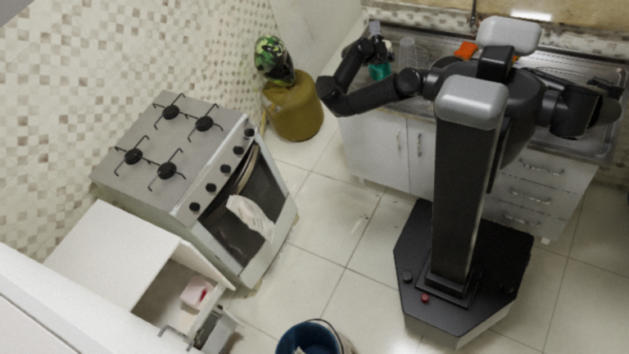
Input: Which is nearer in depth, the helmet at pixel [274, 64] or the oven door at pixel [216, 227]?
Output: The oven door, I think.
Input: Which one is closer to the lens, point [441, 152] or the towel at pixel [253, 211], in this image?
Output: Point [441, 152] is closer to the camera.
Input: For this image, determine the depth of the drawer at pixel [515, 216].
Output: I'd say 2.13 m.
